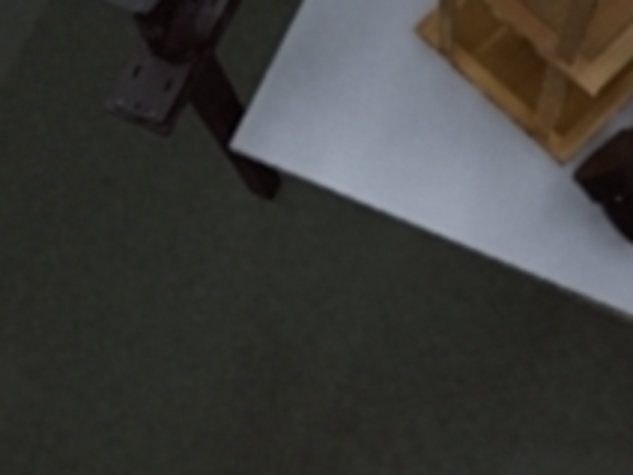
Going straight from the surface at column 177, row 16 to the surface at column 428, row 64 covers 28.1 cm.
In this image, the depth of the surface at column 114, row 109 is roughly 101.2 cm.
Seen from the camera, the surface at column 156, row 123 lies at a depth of 99.4 cm.
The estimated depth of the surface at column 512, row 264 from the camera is 94.8 cm.
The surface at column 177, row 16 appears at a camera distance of 90.0 cm.
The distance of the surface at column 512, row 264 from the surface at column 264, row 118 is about 31.1 cm.
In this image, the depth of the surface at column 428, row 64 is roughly 100.1 cm.
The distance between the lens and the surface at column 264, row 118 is 100.8 cm.
